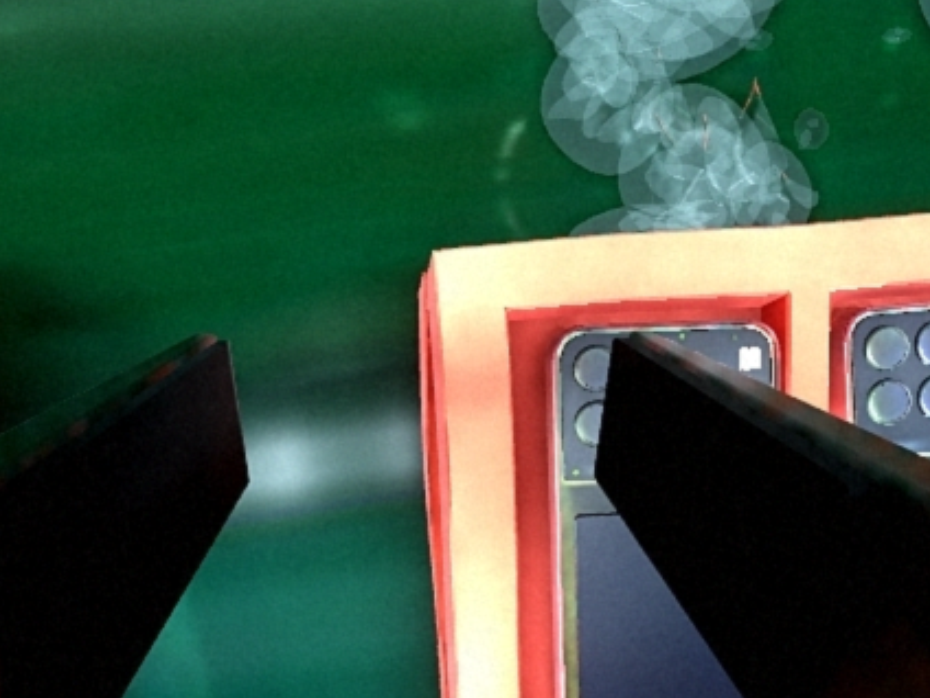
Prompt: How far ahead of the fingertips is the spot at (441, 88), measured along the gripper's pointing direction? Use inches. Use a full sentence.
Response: Along the tool axis, the spot at (441, 88) sits beyond the tool tip by 6.0 in.

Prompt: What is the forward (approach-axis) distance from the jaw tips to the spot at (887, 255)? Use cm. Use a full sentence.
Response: In the gripper's forward direction, the gap from the tips to the spot at (887, 255) measures 8.1 cm.

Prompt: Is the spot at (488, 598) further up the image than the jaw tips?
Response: No.

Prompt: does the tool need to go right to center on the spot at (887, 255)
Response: yes

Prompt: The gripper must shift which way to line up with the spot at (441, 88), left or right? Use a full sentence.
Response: With respect to the fingers, the spot at (441, 88) is located on the right.

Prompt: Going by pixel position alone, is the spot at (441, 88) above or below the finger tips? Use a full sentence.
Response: The spot at (441, 88) appears above the finger tips in the picture.

